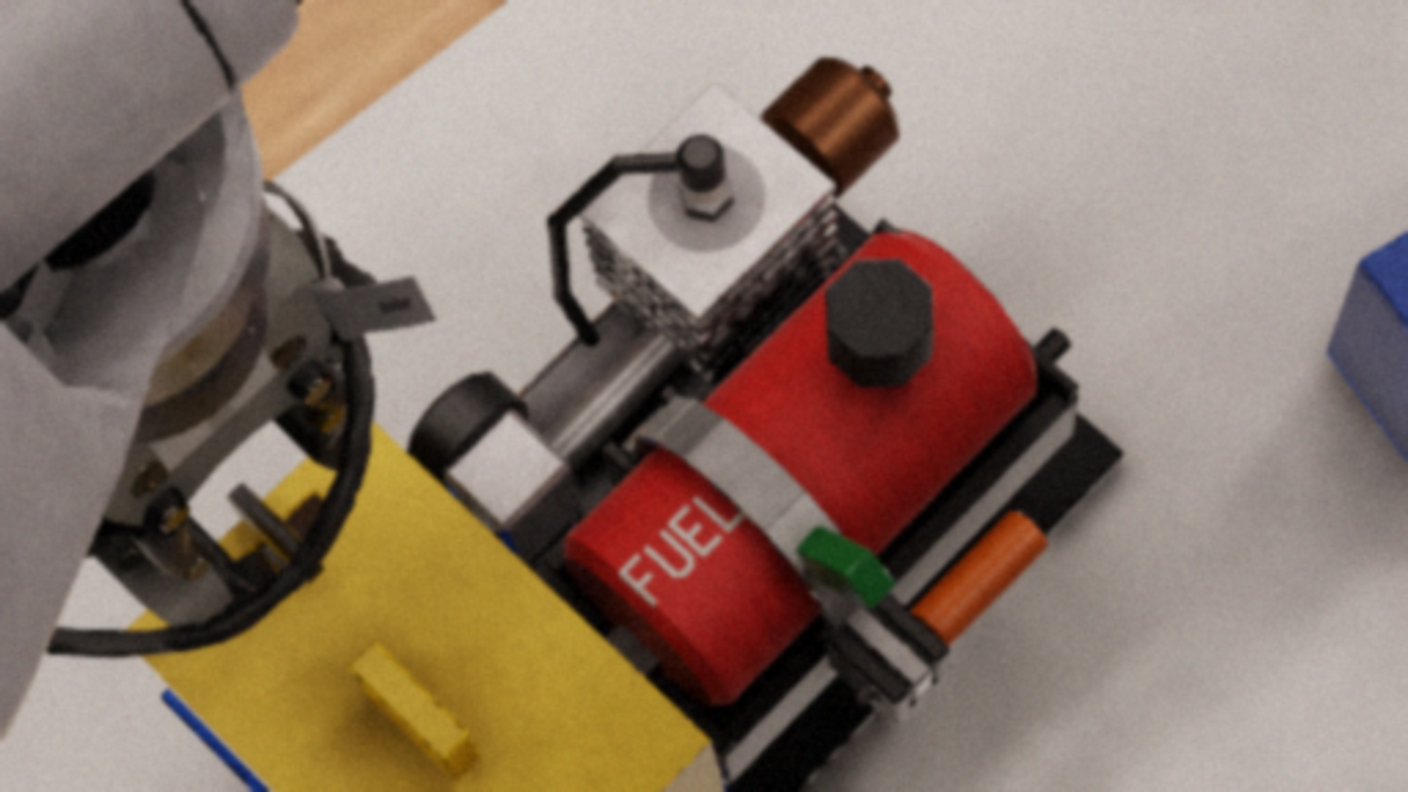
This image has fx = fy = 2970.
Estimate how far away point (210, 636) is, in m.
0.63
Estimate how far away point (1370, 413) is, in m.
0.95
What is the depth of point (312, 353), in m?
0.68
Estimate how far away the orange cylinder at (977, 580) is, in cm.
84.9
